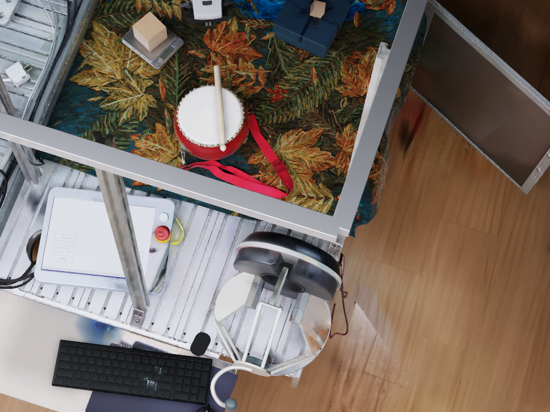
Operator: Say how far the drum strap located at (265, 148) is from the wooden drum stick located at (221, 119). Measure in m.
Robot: 0.17 m
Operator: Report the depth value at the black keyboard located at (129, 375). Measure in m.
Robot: 2.54 m
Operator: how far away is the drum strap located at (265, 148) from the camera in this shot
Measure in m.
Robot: 2.74 m
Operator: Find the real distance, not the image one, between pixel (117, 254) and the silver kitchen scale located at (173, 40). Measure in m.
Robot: 0.60 m
